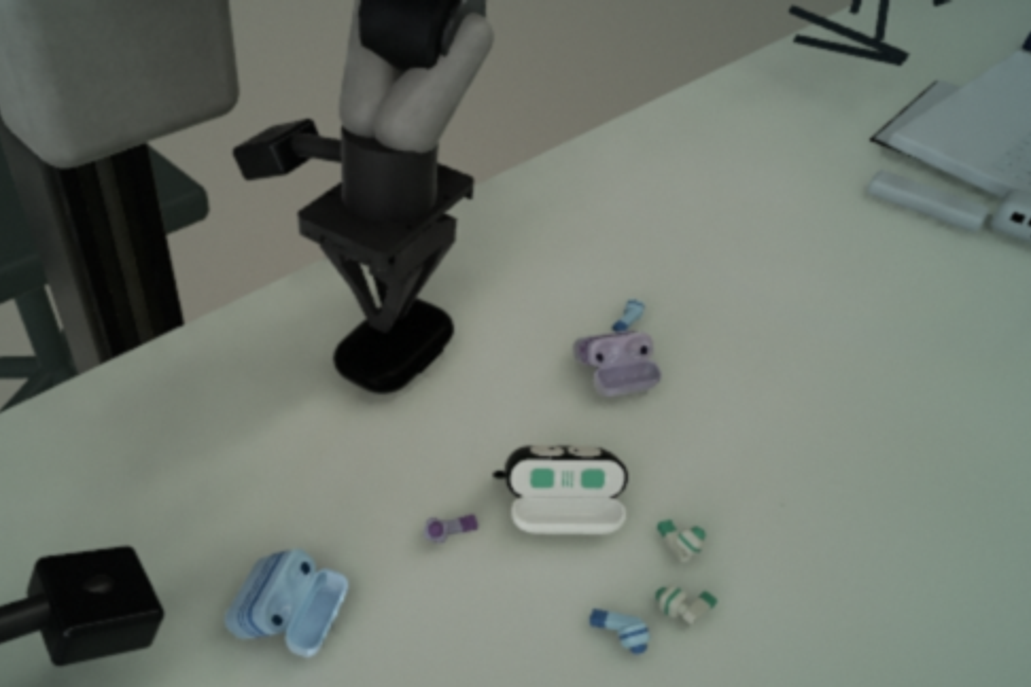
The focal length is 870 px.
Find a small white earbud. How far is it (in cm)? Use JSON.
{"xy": [699, 607], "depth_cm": 47.7}
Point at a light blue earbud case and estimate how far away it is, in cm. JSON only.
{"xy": [312, 605], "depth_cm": 47.1}
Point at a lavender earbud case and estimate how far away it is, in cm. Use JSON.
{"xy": [614, 357], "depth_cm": 60.2}
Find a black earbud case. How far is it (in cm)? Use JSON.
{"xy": [563, 473], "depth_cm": 51.3}
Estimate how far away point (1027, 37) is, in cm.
106.0
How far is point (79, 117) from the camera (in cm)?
61.6
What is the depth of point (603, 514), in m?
0.520
